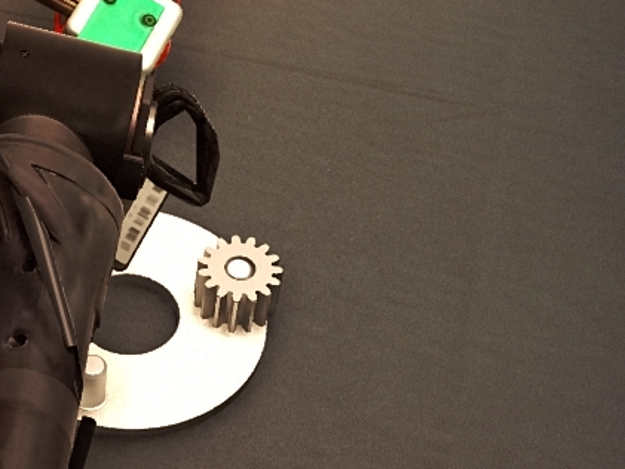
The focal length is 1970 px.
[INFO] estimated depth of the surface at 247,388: 96.1 cm.
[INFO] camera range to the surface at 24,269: 63.5 cm.
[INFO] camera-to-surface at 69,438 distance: 60.8 cm.
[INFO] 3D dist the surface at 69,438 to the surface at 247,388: 35.6 cm.
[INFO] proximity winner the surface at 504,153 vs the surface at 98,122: The surface at 98,122.
